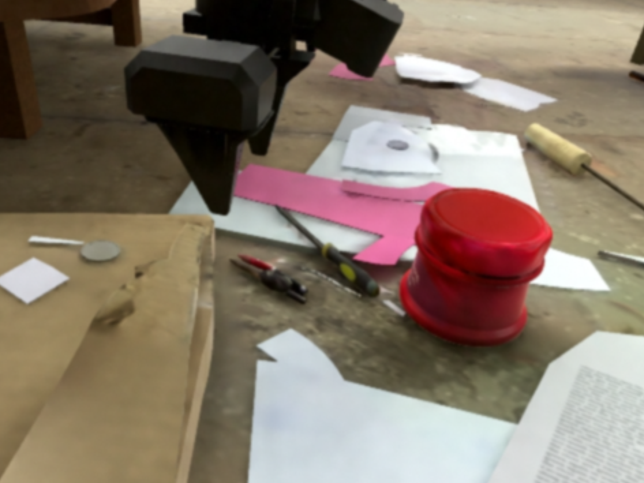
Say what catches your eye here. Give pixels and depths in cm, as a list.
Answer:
- red plastic container (430, 292): 36.9 cm
- screwdriver (366, 285): 39.8 cm

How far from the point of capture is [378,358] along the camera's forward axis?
1.159 ft

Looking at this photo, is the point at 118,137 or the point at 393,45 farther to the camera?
the point at 393,45

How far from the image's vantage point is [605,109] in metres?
0.87

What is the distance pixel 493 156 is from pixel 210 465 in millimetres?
506

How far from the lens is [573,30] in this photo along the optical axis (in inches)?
57.13

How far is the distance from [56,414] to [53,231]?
17.7 cm

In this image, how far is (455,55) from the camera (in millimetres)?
1097

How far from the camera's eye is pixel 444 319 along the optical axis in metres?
0.37

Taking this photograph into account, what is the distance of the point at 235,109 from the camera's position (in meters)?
0.23

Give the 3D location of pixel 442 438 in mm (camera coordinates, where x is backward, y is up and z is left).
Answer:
(-304, -109, -67)

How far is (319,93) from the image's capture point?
80.9 centimetres

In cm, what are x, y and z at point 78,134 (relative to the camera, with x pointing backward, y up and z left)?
(-60.1, 12.4, 28.1)

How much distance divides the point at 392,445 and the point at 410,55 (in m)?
0.91

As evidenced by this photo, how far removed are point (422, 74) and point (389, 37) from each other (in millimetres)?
687

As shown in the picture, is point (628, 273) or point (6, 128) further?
point (6, 128)

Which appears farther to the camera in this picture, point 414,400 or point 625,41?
point 625,41

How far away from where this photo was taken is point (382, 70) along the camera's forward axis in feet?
3.12
